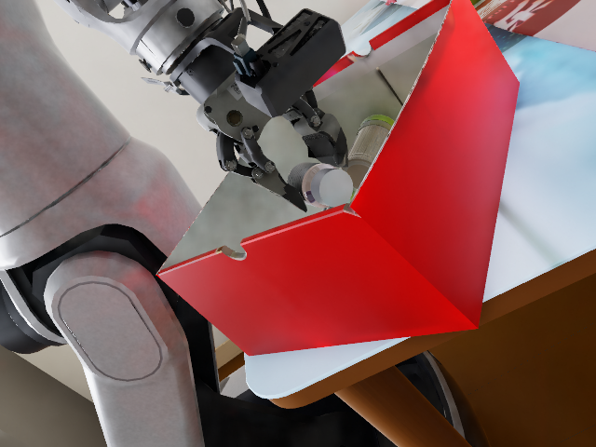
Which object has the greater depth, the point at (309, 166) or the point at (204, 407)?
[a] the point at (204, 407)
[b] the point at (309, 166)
a
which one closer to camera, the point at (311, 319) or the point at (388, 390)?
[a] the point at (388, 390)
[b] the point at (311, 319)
b
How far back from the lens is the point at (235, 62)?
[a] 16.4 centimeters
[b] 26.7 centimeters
b
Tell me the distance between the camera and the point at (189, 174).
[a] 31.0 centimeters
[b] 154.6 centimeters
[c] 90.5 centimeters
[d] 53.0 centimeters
b
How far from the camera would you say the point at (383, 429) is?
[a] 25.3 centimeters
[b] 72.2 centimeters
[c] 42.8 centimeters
c
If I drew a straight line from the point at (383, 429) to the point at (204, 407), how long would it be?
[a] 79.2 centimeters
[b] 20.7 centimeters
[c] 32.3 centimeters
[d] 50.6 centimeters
d
